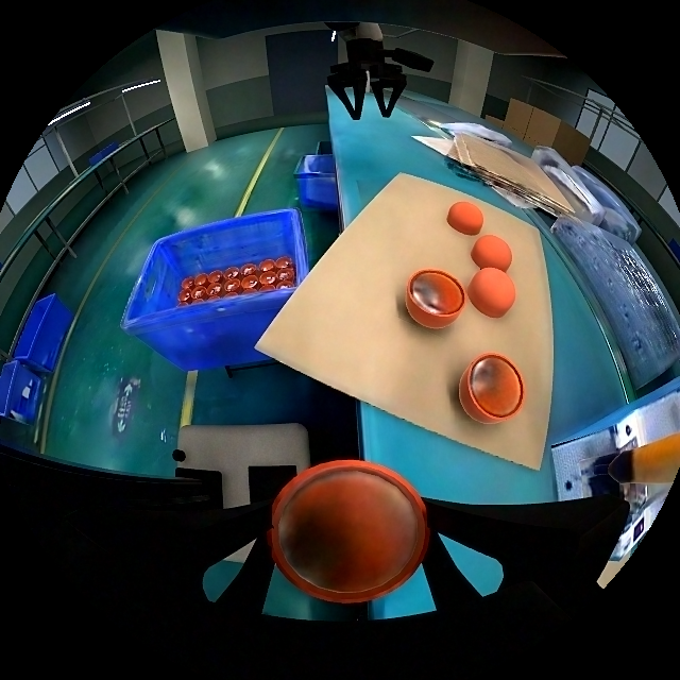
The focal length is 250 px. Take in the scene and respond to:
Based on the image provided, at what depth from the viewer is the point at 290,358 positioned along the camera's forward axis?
0.217m

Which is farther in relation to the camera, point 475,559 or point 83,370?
point 83,370

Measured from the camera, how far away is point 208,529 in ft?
0.112

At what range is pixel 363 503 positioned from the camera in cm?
7.0

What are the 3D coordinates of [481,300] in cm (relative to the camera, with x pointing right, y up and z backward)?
(14.9, 4.2, -23.1)

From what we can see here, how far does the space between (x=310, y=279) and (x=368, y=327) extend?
8.4cm

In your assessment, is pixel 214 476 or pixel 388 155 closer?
pixel 388 155

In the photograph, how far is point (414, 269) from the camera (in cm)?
27.0

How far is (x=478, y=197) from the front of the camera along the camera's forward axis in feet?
1.268

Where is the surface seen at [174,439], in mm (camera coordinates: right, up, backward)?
(-712, -428, -854)

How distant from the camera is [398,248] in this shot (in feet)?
0.947

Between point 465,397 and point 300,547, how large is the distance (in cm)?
15.6

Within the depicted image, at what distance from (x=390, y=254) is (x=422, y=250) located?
0.044 meters

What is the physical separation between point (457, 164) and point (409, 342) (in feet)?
1.677

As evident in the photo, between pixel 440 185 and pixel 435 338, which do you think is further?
pixel 440 185

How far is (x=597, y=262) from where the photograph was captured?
250mm

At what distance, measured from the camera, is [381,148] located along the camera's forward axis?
50.4cm

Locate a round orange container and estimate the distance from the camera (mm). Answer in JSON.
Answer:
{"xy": [337, 508], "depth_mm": 70}
